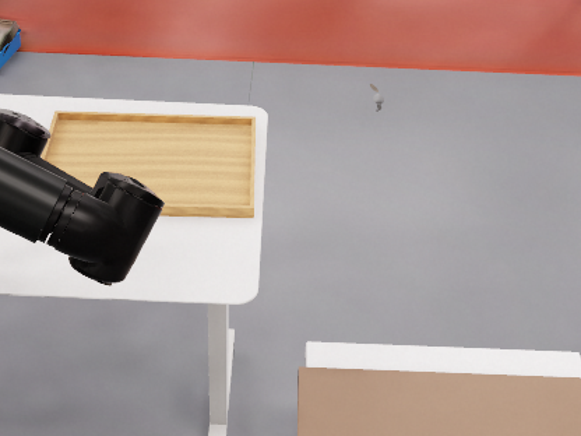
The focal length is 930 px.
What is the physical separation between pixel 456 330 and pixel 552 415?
2.670 feet

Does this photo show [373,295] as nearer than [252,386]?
No

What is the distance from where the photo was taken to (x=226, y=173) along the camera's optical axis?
1.849 meters

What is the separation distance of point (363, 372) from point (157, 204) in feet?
2.850

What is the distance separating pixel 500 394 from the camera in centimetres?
186.8

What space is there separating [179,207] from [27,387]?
95.2cm

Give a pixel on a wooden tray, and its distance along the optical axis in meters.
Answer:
[221,119], 1.968 meters

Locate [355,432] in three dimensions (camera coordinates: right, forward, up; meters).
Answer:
(0.124, 1.783, -0.411)

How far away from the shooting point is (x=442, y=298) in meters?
2.739

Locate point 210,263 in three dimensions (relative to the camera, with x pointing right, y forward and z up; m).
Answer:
(-0.143, 1.665, -0.081)

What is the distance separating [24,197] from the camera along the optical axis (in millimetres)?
1072

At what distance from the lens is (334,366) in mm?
1930

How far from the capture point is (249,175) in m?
1.849

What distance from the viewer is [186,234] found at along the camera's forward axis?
172.1cm

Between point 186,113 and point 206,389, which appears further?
point 206,389

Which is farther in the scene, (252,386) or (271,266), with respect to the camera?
(271,266)

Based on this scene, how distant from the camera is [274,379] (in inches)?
97.59

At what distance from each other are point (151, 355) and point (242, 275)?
967 mm
